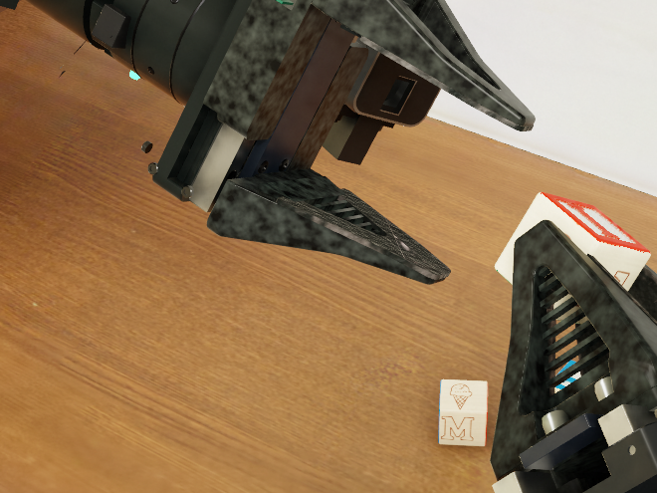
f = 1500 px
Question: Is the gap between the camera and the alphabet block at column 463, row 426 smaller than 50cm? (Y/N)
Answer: N

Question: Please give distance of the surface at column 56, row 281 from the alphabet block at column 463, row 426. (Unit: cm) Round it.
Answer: 34cm

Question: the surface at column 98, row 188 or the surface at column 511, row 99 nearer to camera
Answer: the surface at column 511, row 99

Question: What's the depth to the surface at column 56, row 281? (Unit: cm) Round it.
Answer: 110cm

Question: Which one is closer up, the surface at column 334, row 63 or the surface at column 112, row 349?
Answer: the surface at column 334, row 63

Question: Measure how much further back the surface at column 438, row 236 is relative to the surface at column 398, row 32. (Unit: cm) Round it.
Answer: 64cm

